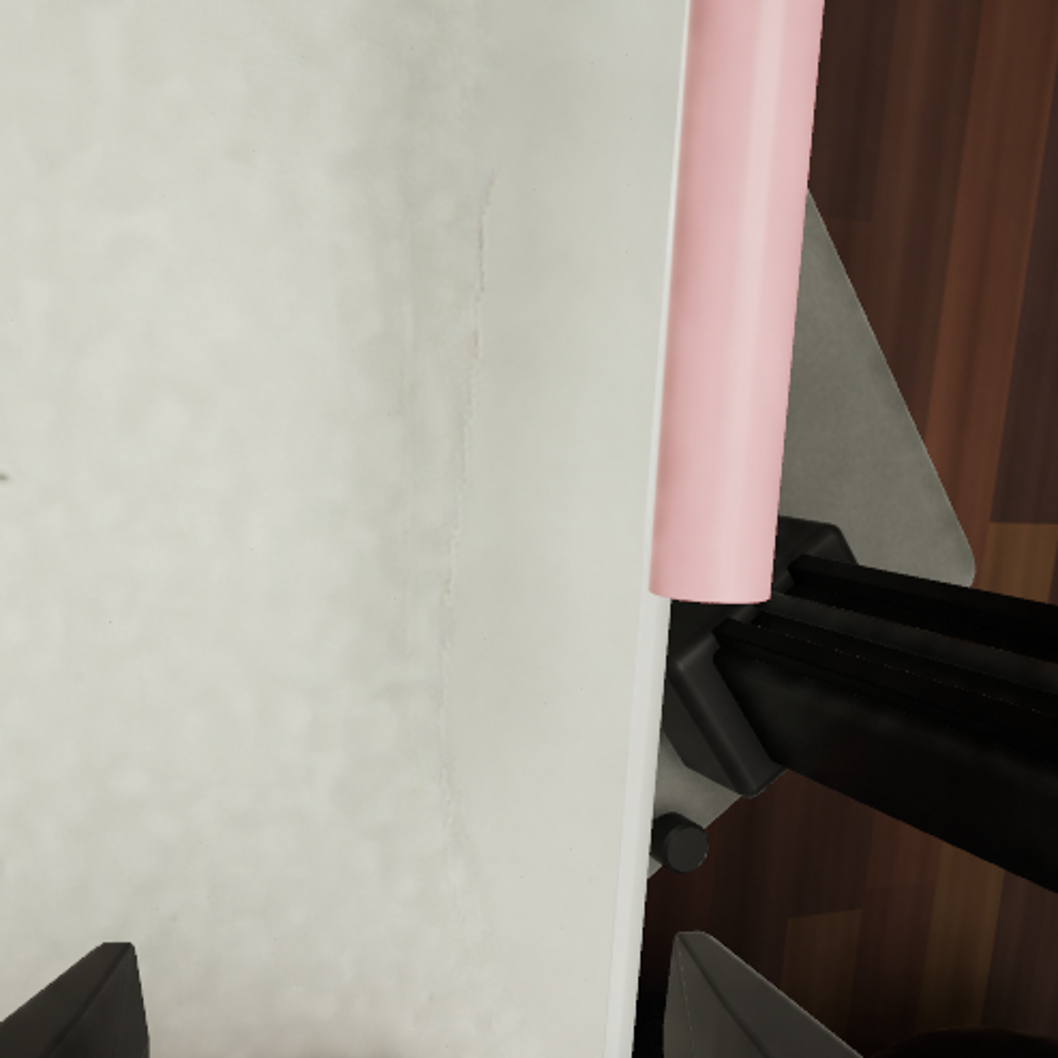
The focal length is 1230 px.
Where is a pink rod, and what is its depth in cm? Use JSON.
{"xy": [692, 538], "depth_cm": 16.3}
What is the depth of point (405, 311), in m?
0.263
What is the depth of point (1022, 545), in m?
1.252
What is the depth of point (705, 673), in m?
0.805
